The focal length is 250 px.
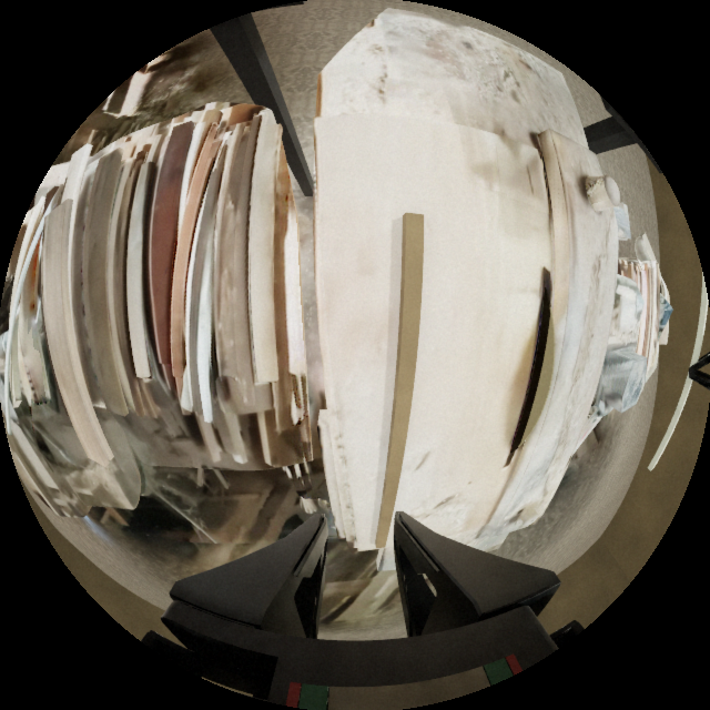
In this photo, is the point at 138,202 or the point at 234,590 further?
the point at 138,202

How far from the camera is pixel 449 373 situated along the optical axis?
0.17 metres

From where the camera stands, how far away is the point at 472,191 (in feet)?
0.42

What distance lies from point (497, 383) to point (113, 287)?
1.384ft

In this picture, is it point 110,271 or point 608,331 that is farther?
point 110,271

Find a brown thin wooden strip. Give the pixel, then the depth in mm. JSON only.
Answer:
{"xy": [399, 417], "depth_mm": 165}

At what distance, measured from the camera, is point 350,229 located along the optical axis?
0.14 m

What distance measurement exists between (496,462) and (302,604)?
0.22 meters

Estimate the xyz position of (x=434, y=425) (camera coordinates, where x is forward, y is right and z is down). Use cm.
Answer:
(18.1, 6.2, 5.5)

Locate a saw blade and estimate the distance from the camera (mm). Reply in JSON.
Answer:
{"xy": [545, 367], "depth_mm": 156}

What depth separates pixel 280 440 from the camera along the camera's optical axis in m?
0.34

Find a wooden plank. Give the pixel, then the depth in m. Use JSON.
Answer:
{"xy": [92, 448], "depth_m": 0.171}

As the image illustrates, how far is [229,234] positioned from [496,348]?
0.26 meters

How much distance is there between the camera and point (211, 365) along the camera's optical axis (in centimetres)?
24.0

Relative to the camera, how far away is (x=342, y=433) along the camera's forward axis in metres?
0.18

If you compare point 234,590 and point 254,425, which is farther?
point 254,425

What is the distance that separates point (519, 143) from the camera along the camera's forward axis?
0.363ft

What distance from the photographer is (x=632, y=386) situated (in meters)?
0.15

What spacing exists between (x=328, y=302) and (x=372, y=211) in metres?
0.06

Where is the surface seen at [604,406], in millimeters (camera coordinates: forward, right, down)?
(193, 316, 65)
